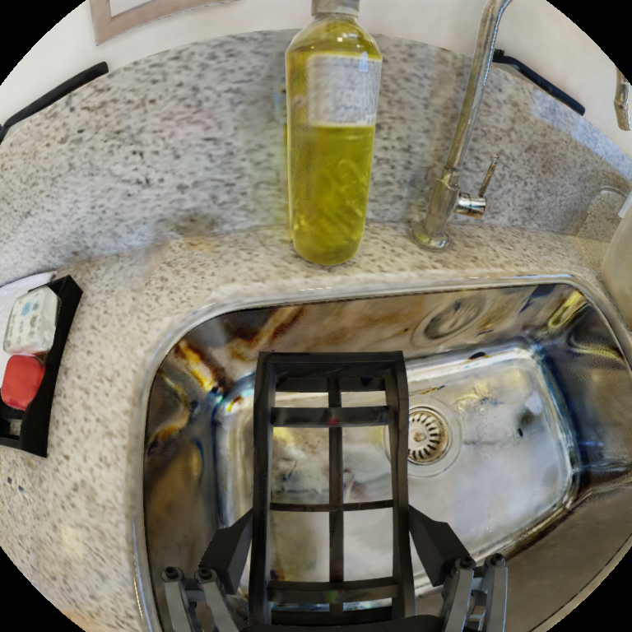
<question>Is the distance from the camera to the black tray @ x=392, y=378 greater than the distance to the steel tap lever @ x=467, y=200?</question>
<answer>no</answer>
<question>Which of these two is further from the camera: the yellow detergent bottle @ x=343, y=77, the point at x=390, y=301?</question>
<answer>the point at x=390, y=301</answer>
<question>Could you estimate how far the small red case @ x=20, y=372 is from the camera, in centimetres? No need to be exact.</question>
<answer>about 13 cm</answer>
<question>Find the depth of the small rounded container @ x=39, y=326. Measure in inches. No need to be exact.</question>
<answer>about 6 in</answer>
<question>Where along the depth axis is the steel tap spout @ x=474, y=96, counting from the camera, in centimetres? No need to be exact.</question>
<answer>about 13 cm</answer>
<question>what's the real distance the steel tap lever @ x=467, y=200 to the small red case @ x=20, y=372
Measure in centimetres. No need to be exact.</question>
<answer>about 43 cm</answer>
